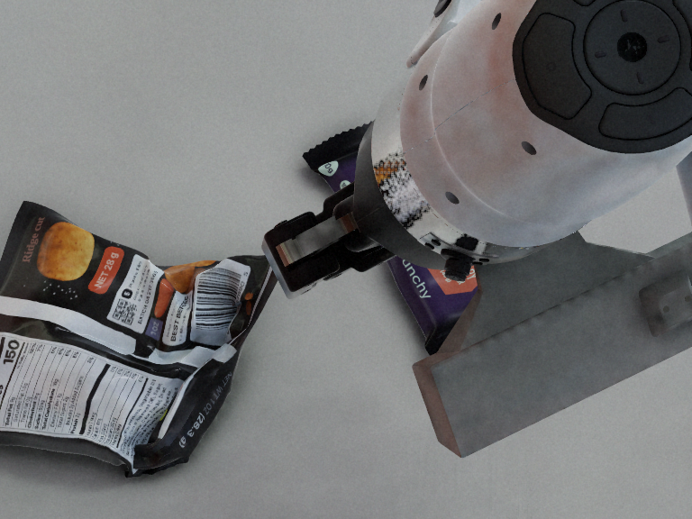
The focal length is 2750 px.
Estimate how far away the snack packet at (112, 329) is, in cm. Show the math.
Physical span ≈ 10.3 cm
Edges: (84, 455), (131, 247)
Span in the image = √((131 - 84)² + (455 - 247)²) = 213 px
Distance = focal length × physical span / span in the image = 2750 × 10.3 / 213 = 133.0 cm
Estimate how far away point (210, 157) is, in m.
1.385
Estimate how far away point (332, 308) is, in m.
1.327
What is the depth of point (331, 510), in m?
1.263
